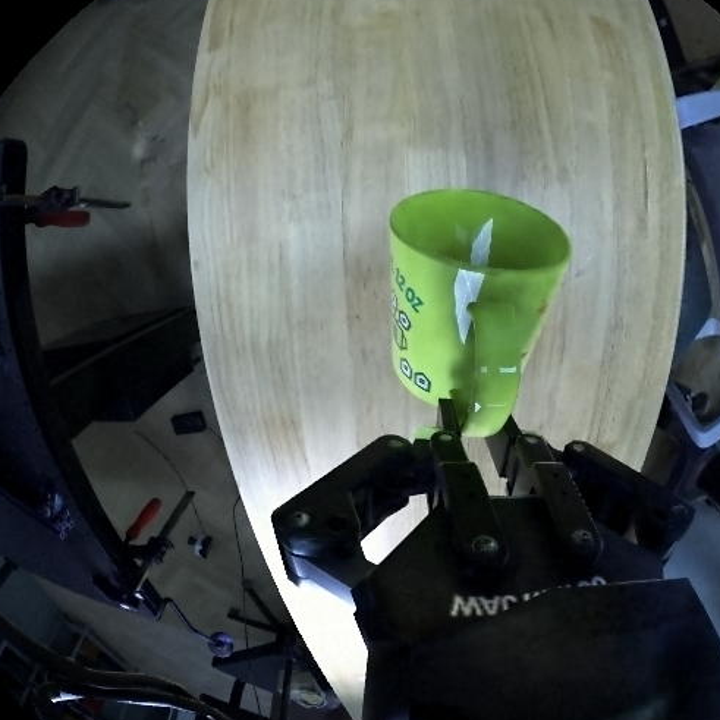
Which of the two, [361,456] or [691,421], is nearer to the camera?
[361,456]

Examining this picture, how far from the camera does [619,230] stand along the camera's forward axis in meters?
0.25

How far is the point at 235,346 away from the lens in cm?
29.5

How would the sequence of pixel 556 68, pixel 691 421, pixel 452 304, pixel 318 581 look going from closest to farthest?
1. pixel 318 581
2. pixel 452 304
3. pixel 556 68
4. pixel 691 421

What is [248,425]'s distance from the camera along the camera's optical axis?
31.9 cm

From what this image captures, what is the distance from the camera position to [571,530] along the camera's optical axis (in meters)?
0.06

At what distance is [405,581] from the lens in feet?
0.20

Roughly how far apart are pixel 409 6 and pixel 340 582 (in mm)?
403

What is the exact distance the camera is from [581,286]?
266 millimetres

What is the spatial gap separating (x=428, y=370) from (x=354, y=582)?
117 millimetres

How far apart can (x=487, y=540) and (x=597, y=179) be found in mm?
333

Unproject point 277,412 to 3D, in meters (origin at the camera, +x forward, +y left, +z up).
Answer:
(0.314, 0.078, -0.049)

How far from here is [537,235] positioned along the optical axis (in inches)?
6.09

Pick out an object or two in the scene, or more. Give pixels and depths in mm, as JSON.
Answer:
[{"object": "lime-green mug", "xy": [445, 291], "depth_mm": 128}]

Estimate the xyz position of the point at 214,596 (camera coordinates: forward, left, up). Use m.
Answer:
(1.422, 0.835, -1.244)

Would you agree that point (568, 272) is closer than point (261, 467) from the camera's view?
Yes

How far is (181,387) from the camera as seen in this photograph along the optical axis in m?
1.05

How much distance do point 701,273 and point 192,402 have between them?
4.816ft
